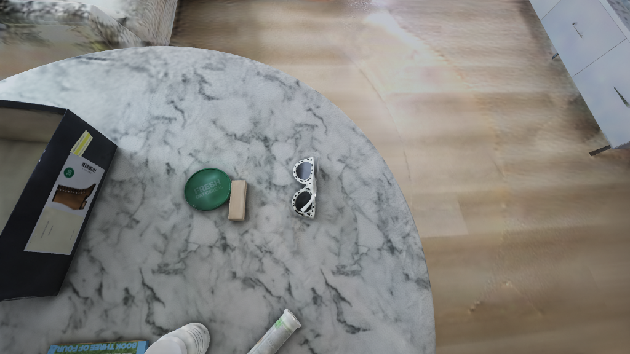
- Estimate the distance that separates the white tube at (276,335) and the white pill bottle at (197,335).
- 10.9 centimetres.
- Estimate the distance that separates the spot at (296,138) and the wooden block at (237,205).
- 18.6 centimetres.
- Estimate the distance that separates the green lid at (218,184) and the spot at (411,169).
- 115.9 centimetres.
